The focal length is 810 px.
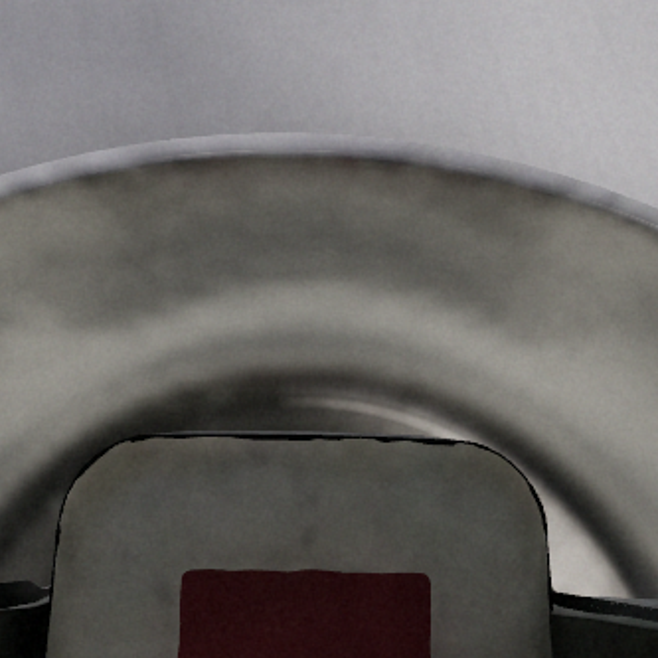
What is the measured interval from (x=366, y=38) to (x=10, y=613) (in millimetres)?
96

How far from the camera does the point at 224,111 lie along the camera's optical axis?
4.87 inches

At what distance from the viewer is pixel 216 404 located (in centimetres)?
10.8

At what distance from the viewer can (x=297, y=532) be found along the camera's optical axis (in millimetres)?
71

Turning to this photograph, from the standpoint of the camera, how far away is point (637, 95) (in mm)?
125

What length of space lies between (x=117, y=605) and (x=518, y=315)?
42mm

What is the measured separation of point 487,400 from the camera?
0.345ft

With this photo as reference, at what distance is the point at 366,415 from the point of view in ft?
0.355

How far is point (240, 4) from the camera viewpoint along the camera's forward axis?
127 mm

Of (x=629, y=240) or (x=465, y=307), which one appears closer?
(x=629, y=240)

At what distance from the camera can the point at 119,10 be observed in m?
0.126

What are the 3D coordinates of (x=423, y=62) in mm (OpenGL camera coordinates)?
(15, 43, -125)

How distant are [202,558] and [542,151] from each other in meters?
0.083

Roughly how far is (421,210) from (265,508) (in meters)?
0.030

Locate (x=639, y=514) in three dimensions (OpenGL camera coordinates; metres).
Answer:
(0.037, -0.022, -0.102)

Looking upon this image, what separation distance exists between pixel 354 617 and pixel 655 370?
0.032 metres

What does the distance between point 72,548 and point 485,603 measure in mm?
35

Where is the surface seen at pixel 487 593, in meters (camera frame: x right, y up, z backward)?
(0.013, -0.022, -0.071)

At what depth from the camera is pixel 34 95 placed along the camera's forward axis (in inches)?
4.88

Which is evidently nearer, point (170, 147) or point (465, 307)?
point (170, 147)
